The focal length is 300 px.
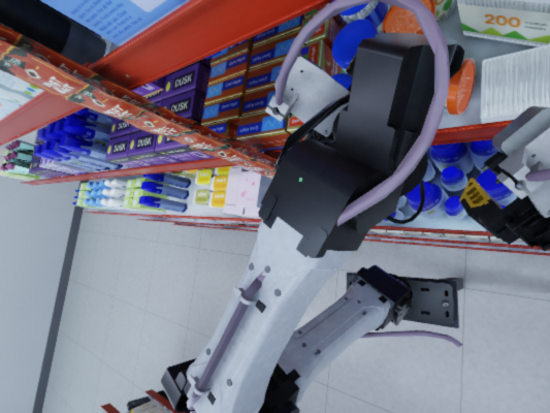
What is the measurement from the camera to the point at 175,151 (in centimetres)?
70.0

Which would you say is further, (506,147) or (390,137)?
(506,147)

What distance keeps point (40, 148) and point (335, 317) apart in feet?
3.484

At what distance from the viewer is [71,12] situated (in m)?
0.282

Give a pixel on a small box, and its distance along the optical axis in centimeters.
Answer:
(232, 190), 90.5 centimeters

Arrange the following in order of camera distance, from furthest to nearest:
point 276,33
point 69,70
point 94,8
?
point 276,33
point 69,70
point 94,8

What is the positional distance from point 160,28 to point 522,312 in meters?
1.475

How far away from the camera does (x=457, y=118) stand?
0.411m

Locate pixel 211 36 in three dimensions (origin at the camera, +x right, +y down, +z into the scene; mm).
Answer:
(-57, -152, 274)

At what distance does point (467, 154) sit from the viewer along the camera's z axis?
58.0 centimetres

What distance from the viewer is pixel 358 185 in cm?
19.2

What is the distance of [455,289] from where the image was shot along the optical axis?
1.701 feet

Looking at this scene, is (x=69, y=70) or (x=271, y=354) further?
(x=69, y=70)

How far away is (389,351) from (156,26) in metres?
1.551

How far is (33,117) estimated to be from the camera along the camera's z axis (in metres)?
0.574

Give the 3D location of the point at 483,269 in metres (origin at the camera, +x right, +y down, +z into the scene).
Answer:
(0.874, 0.266, 1.227)

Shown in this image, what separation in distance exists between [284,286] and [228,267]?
1999 mm

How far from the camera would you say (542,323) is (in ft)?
3.564
